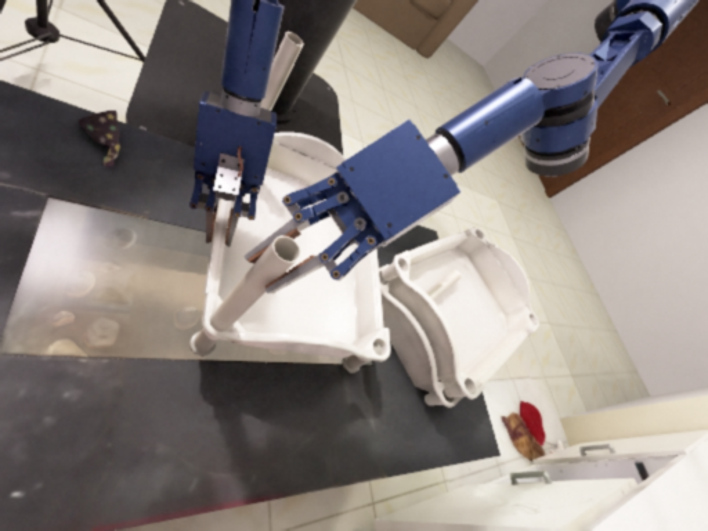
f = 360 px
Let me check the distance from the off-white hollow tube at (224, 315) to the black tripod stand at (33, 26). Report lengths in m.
1.042 m.
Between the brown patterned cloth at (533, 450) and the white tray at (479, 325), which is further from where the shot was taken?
The brown patterned cloth.
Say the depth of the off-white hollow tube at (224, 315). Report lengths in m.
0.394 m.
